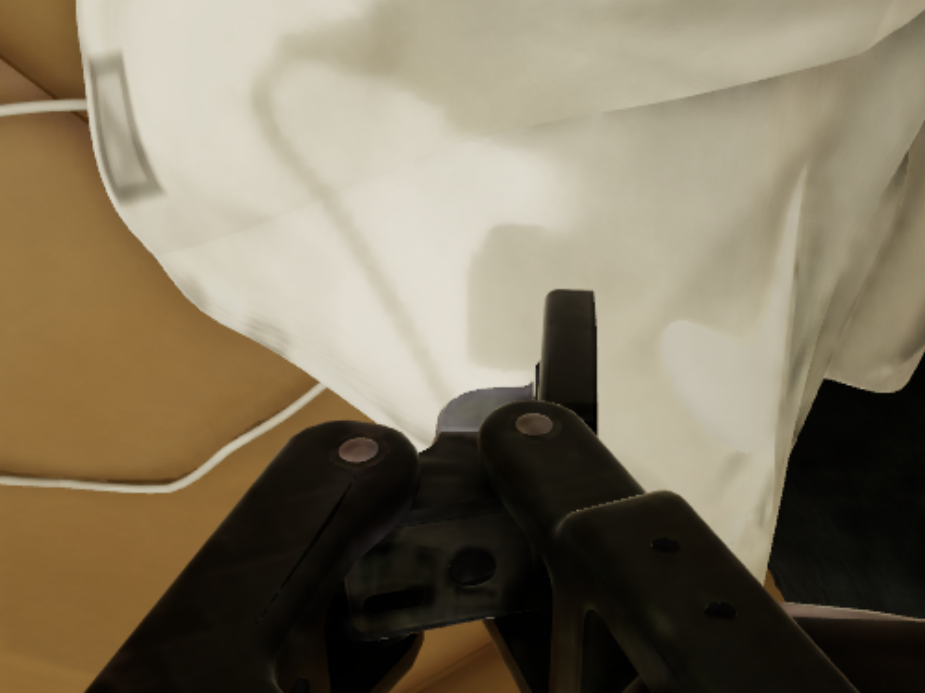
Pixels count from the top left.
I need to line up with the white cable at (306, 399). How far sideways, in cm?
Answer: left by 14.5
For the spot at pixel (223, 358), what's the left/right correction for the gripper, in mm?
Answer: left by 175
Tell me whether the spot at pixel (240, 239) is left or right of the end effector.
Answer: left
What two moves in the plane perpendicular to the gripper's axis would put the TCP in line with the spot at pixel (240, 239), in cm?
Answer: left by 13.6, then down by 4.4
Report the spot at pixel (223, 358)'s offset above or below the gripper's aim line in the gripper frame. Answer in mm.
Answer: down by 122
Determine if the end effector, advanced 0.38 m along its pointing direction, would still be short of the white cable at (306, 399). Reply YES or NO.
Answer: NO
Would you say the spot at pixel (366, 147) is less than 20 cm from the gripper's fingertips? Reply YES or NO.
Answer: YES
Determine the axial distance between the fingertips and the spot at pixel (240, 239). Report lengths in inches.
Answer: 6.0
